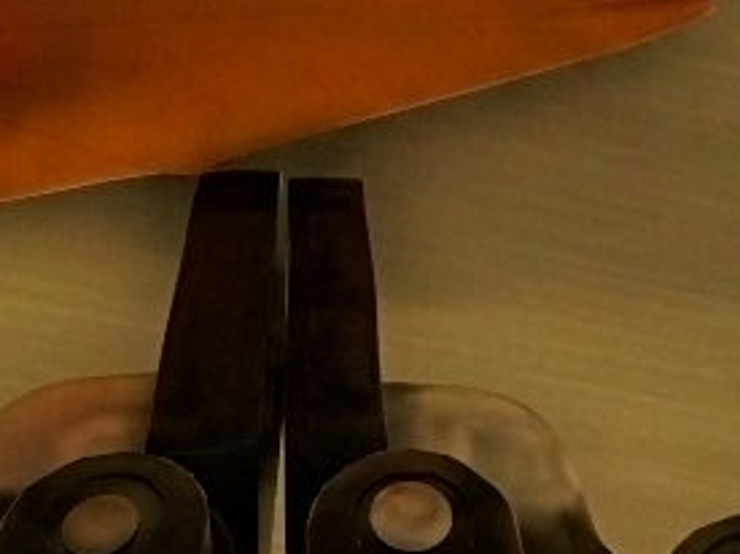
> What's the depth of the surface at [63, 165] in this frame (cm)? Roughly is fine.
10
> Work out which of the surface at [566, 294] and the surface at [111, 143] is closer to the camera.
surface at [111, 143]
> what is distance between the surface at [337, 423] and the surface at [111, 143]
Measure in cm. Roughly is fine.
3
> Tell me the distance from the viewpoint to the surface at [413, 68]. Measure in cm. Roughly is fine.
9
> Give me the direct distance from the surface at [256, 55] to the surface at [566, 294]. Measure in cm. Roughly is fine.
5
